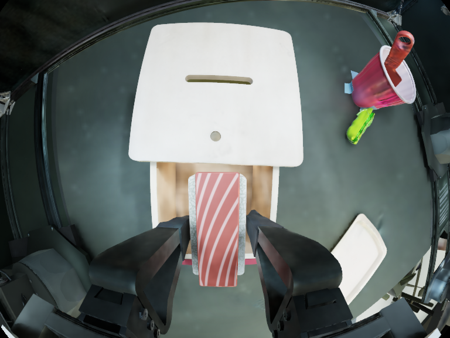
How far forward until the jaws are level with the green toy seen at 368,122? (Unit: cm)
15.3 cm
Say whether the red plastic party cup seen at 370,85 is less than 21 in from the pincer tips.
yes
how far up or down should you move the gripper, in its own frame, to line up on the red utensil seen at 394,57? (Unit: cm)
up: 16.2 cm
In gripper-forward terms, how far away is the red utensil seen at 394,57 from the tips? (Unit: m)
0.082 m
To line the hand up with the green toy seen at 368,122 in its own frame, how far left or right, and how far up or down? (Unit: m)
right: 0.248 m; up: 0.060 m
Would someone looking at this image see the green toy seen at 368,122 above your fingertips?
yes
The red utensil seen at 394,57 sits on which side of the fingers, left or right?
right
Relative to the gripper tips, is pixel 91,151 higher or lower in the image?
higher
